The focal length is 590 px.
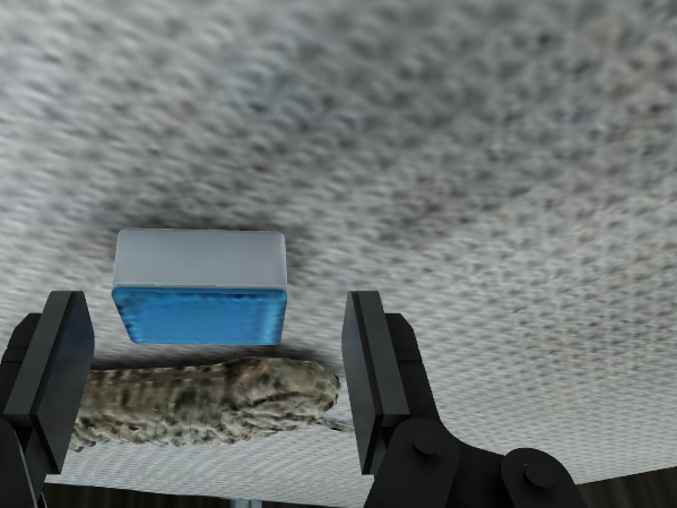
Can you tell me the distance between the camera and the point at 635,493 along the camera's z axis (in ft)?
2.810

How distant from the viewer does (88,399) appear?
0.207m

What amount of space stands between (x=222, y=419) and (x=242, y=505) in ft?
2.179

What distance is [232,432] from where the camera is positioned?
0.755ft

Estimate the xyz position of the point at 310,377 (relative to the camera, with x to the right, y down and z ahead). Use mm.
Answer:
(-13, 47, 222)

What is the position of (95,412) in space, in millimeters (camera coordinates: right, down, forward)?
(-90, 59, 204)

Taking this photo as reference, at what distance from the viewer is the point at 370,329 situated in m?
0.132

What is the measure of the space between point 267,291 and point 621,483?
2.848 ft

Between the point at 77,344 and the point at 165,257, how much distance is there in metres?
0.030

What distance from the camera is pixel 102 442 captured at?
0.229 m

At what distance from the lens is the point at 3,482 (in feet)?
0.306

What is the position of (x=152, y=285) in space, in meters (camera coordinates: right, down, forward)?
(-0.047, 0.008, 0.141)

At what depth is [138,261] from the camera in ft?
0.469

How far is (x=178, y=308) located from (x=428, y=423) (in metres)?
0.069

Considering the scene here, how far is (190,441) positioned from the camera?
231 mm

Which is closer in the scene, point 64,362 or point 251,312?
point 64,362

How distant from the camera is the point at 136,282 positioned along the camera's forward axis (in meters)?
0.140

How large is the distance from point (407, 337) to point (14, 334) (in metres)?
0.089
